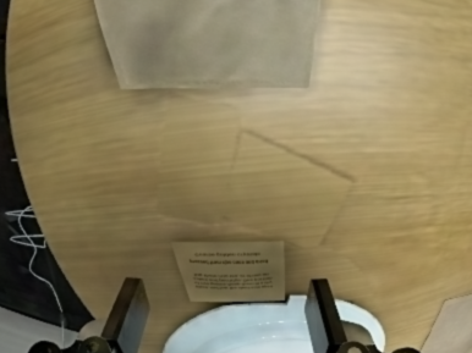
Width of the small paper packet @ column 251, row 275 please.
[1] 6.1 centimetres [2] 4.1 centimetres
[1]
Estimate depth: the small paper packet @ column 251, row 275.
[1] 31.8 centimetres [2] 16.7 centimetres
[2]
